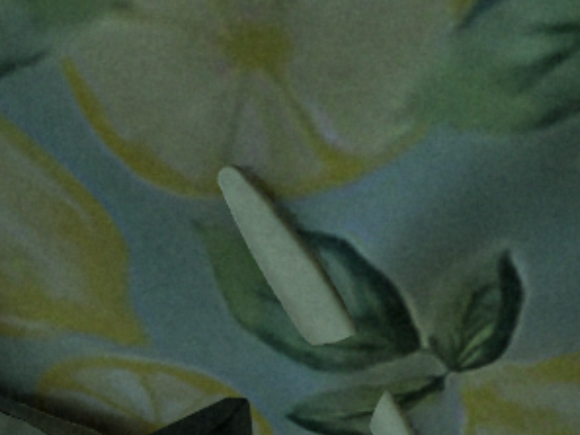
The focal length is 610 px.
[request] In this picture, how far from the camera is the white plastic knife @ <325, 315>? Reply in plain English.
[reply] Relative to the camera, the white plastic knife @ <325, 315> sits at a depth of 13.4 centimetres.
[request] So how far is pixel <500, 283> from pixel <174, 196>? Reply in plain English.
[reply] The estimated distance from pixel <174, 196> to pixel <500, 283> is 7.3 centimetres.
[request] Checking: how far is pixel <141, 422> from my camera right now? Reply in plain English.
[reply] From where the picture was taken, pixel <141, 422> is about 16.6 centimetres away.
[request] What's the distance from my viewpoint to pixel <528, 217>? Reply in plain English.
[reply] Seen from the camera, pixel <528, 217> lies at a depth of 11.7 centimetres.
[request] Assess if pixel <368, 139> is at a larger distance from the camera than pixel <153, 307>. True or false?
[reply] false
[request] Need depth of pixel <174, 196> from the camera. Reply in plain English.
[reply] The scene depth at pixel <174, 196> is 12.6 centimetres.
